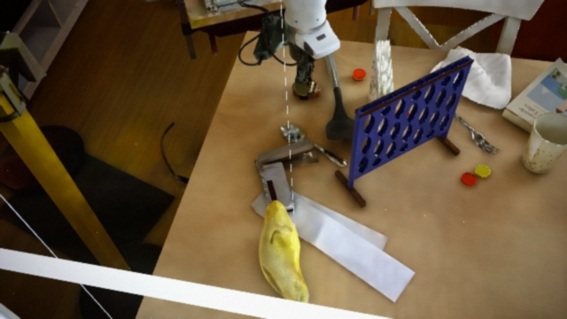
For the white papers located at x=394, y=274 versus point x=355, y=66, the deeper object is point x=355, y=66.
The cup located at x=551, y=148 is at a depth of 98.6 centimetres.
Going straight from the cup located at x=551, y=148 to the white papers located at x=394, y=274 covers 40.2 centimetres.
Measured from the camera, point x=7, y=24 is 210.4 centimetres away.
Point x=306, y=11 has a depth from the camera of 99.2 centimetres.
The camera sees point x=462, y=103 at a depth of 119.6 centimetres.
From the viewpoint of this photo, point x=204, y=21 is 147.1 centimetres away.
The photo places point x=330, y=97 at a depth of 122.5 centimetres.
